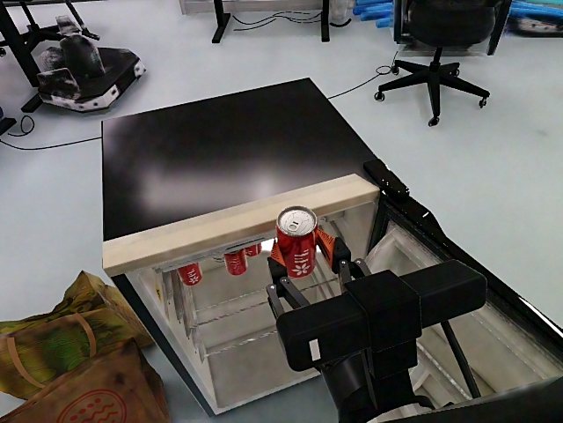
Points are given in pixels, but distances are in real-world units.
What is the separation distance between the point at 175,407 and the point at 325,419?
1.521ft

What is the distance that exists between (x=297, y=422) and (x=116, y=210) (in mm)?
868

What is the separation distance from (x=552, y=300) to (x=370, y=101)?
145.0 cm

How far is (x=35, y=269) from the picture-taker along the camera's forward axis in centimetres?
149.5

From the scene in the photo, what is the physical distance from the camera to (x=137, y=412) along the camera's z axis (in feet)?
3.276

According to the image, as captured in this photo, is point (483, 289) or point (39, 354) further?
point (39, 354)

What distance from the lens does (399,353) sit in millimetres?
280

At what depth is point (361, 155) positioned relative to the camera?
645mm

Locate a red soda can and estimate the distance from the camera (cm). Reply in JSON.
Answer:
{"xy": [296, 236], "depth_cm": 45.7}

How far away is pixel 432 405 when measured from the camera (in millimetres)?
313

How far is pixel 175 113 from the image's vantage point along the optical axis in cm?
76.1

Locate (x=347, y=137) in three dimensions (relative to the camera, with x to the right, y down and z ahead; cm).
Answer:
(12.3, -13.8, 68.1)

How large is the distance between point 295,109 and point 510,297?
0.509 m

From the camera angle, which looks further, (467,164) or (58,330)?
(467,164)

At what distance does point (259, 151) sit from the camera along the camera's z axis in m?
0.664

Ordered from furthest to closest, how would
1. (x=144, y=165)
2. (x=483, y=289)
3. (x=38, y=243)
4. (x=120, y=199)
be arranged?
(x=38, y=243), (x=144, y=165), (x=120, y=199), (x=483, y=289)

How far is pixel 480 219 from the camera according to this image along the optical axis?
1.585 metres

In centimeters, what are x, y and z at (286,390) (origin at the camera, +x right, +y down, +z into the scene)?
(1.5, 56.5, 114.3)
